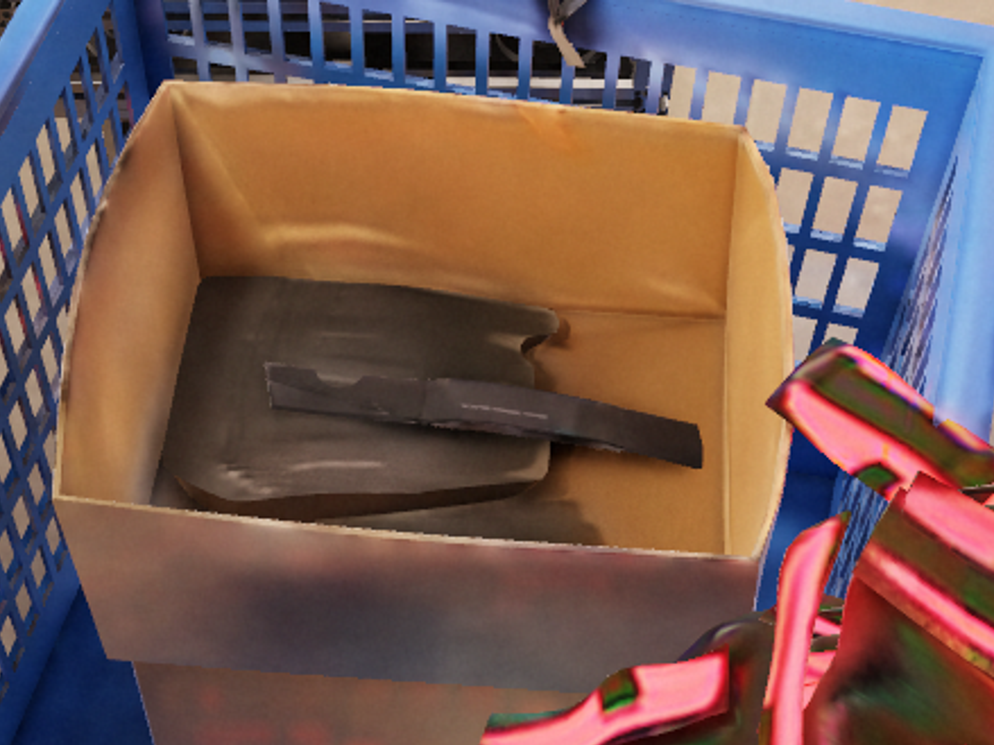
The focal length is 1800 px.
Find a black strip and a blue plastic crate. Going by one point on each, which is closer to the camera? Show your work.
Black strip: at (562, 413), depth ≈ 120.6 cm
Blue plastic crate: at (972, 136), depth ≈ 107.4 cm
Comparison: 107.4 < 120.6
Answer: blue plastic crate
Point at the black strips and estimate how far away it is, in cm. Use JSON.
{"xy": [410, 463], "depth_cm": 119.3}
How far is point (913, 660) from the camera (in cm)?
72.8
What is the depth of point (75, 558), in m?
1.036
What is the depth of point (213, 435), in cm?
119.9
